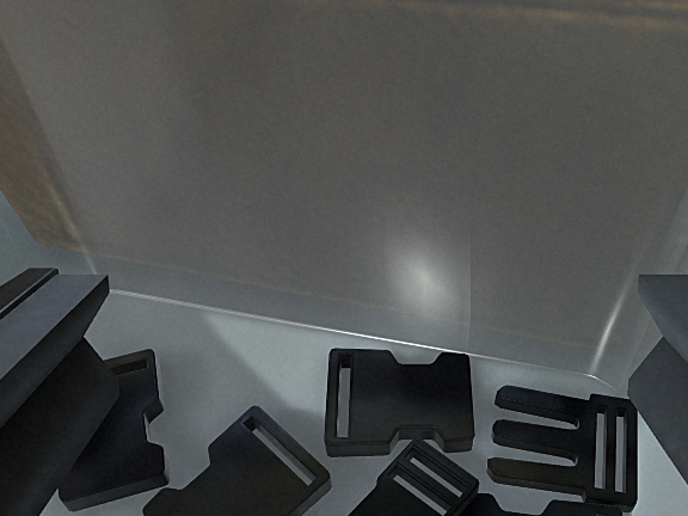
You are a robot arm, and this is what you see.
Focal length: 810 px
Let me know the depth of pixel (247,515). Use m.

About 0.305 metres

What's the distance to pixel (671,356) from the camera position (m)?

About 0.114 metres

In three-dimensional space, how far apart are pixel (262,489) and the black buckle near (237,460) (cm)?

About 1.6 centimetres

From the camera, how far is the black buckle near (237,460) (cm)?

About 31.9 centimetres

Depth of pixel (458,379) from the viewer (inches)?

About 13.2 inches

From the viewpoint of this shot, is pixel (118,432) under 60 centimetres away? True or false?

True

